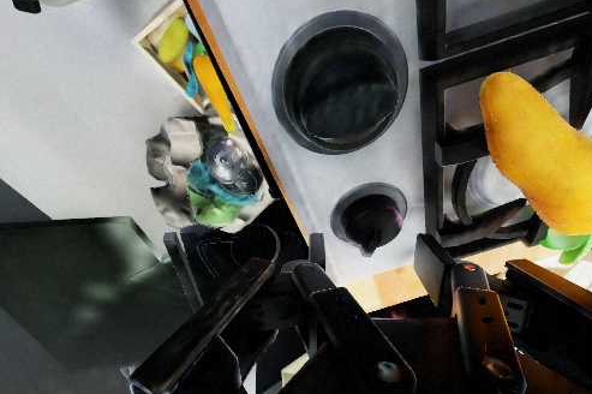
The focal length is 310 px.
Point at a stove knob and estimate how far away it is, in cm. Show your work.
Pixel: (383, 214)
Edges: (347, 240), (396, 203)
Span in the image = sqrt((396 - 347)^2 + (240 - 203)^2) = 61 px
Actual span: about 3.6 cm
Depth = focal length * actual span / span in the image = 310 * 3.6 / 61 = 18.3 cm
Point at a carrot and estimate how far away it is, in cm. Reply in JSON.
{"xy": [522, 139], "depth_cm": 12.3}
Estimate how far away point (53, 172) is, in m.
0.71
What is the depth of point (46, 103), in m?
0.62
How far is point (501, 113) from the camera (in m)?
0.12
